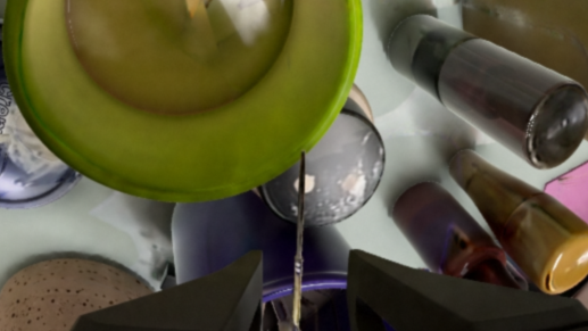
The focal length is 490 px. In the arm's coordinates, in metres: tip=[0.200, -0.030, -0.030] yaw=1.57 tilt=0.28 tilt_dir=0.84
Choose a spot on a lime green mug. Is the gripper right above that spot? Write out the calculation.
Lime green mug: pixel (123, 34)
Where the gripper would land: (272, 192)
Gap right in the image ≈ -0.045 m
Gap up in the image ≈ 0.051 m
Image right, in the arm's axes = (cos(yaw), sin(yaw)) = (cos(1.57), sin(1.57)) = (0.001, 1.000)
Image up, in the arm's axes = (-sin(yaw), cos(yaw)) = (-1.000, 0.001)
Move = gap right × image right + gap up × image up = -0.045 × (0.001, 1.000) + 0.051 × (-1.000, 0.001) = (-0.051, -0.045) m
Target = tip + move = (0.200, -0.030) + (-0.051, -0.045) = (0.149, -0.075) m
Length of the move = √((-0.051)² + (-0.045)²) = 0.068 m
Lined up (within 0.02 m)? 0.068 ≥ 0.02, so no
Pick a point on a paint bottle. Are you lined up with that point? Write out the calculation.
Paint bottle: pixel (478, 174)
Where the gripper would land: (272, 192)
Gap right in the image ≈ 0.116 m
Gap up in the image ≈ -0.034 m (measured parallel to the ground, though from here the point appears above the landing spot)
Image right, in the arm's axes = (cos(yaw), sin(yaw)) = (cos(1.57), sin(1.57)) = (0.001, 1.000)
Image up, in the arm's axes = (-sin(yaw), cos(yaw)) = (-1.000, 0.001)
Move = gap right × image right + gap up × image up = 0.116 × (0.001, 1.000) + (-0.034) × (-1.000, 0.001) = (0.034, 0.116) m
Target = tip + move = (0.200, -0.030) + (0.034, 0.116) = (0.234, 0.086) m
Length of the move = √(0.034² + 0.116²) = 0.121 m
Lined up (within 0.02 m)? 0.121 ≥ 0.02, so no
